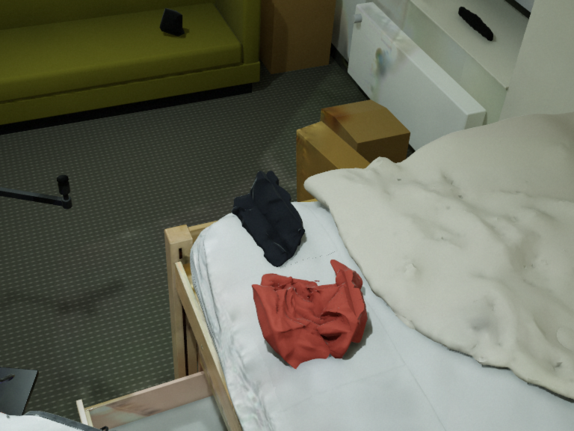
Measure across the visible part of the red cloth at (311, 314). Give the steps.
Actual size ≈ 22.6 cm
Endpoints: (260, 325), (365, 303)
Size in the image = √((365 - 260)² + (325 - 303)²) = 107 px
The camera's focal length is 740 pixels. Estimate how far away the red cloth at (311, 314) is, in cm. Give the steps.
Depth = focal length · actual size / size in the image = 740 · 22.6 / 107 = 156.3 cm
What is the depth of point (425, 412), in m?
1.485
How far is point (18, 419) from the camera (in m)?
1.272
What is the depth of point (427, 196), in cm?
186.4
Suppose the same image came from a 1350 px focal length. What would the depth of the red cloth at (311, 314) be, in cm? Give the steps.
Depth = focal length · actual size / size in the image = 1350 · 22.6 / 107 = 285.1 cm
